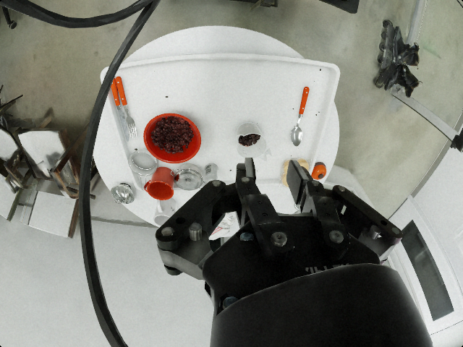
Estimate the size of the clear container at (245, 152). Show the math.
Real size ≈ 10.5 cm
Opposite edges: (242, 123), (256, 157)
Apparent size = √((256 - 242)² + (157 - 123)²) = 37 px
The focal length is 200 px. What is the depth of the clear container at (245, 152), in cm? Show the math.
Distance from the camera = focal length × real size / apparent size = 200 × 10.5 / 37 = 56.8 cm
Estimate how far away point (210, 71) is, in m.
0.457
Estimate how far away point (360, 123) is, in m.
1.407
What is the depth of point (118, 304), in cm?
76.4
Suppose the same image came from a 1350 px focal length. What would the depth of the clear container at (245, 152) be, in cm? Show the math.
Distance from the camera = focal length × real size / apparent size = 1350 × 10.5 / 37 = 383.1 cm
